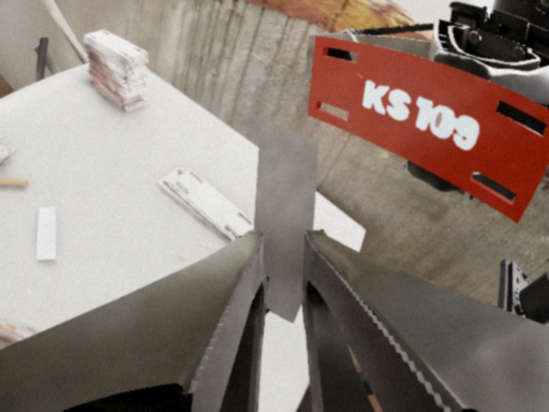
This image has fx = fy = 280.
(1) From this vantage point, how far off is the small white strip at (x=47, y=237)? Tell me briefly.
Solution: 0.142 m or so.
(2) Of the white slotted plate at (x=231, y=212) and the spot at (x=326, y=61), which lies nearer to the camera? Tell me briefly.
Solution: Closer: the spot at (x=326, y=61)
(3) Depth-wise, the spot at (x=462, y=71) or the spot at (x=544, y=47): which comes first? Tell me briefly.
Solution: The spot at (x=462, y=71) is nearer the lens.
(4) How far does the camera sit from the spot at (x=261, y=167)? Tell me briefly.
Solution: It's about 0.071 m away.
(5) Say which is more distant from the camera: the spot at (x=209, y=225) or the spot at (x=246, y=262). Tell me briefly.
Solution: The spot at (x=209, y=225) is the farther one.
